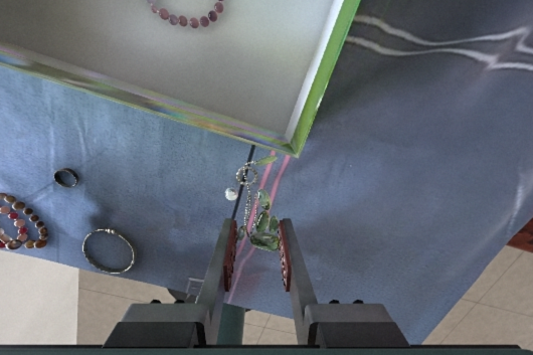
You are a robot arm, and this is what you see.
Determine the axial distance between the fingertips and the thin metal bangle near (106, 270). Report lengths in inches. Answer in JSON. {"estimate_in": 3.4}
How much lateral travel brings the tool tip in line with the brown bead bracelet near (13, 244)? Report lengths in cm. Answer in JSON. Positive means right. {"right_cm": -27.2}
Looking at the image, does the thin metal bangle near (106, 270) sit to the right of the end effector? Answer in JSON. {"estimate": false}
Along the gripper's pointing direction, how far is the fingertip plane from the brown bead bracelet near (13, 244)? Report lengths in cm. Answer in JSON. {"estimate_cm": 7.7}
